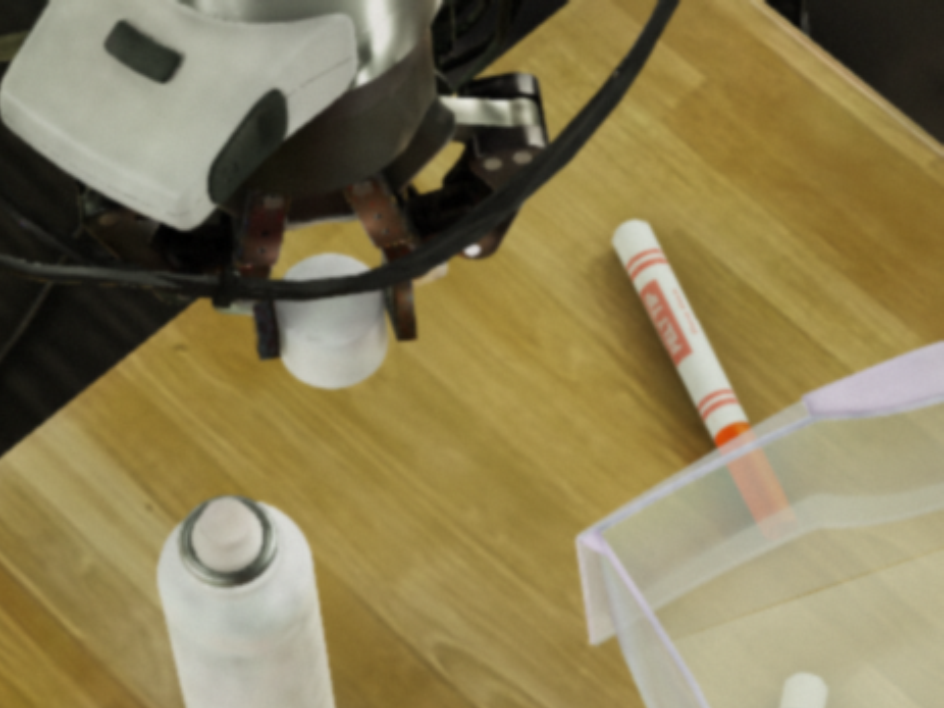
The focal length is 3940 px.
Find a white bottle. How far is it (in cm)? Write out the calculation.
Position in the image: (208, 572)
Endpoints: (173, 654), (321, 632)
Size in the image = √((321 - 173)² + (654 - 632)²) = 150 px
Real size ≈ 4.8 cm
Depth = focal length × real size / size in the image = 3940 × 4.8 / 150 = 126.1 cm
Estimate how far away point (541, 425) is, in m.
1.42
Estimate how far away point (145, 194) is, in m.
1.01
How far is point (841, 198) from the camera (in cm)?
146.3
